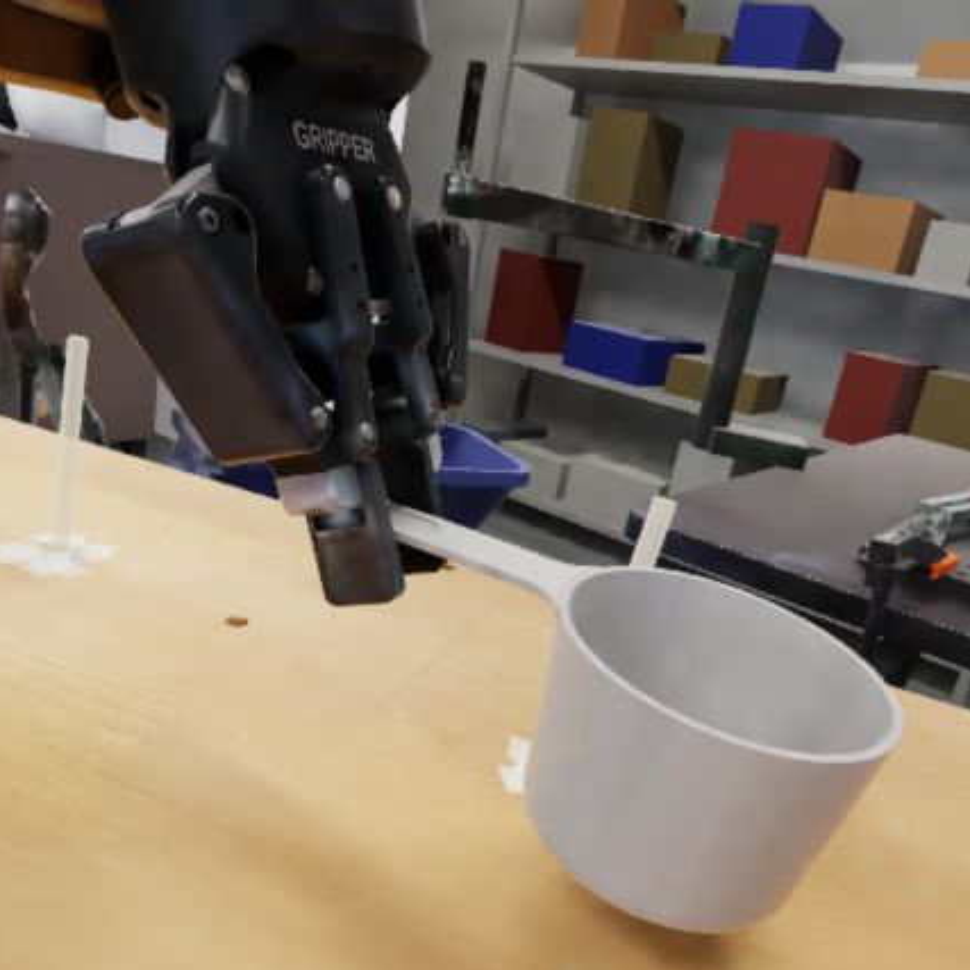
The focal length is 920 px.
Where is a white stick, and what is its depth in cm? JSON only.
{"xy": [67, 448], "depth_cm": 39.1}
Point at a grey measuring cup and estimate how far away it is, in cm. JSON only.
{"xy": [709, 707], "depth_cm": 27.0}
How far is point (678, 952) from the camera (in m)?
0.244
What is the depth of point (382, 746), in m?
0.312
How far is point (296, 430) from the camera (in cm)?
20.2
